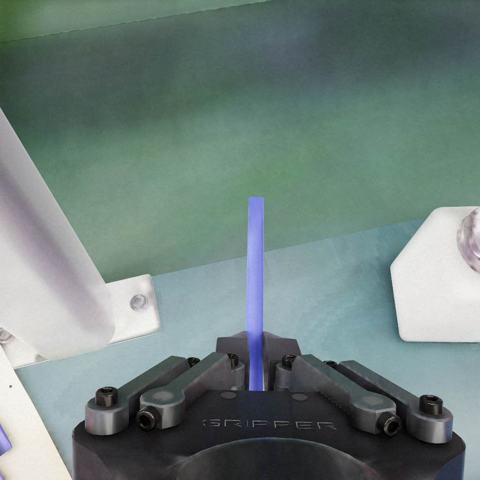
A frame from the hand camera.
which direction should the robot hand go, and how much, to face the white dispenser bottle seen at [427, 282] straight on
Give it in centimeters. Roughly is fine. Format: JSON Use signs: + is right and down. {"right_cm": 10, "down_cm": -2}
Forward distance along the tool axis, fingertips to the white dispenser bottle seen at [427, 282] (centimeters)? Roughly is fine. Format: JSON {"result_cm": 4}
